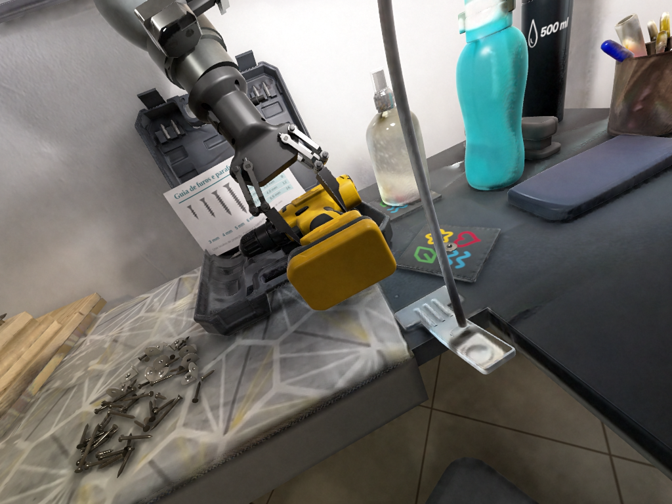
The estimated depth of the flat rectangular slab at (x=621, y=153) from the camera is 313 millimetres.
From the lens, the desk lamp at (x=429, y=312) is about 243 millimetres away.
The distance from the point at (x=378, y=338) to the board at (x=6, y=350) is 485 millimetres.
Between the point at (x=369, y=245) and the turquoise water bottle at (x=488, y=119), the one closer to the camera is the point at (x=369, y=245).
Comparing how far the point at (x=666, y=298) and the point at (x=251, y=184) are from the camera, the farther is the point at (x=251, y=184).
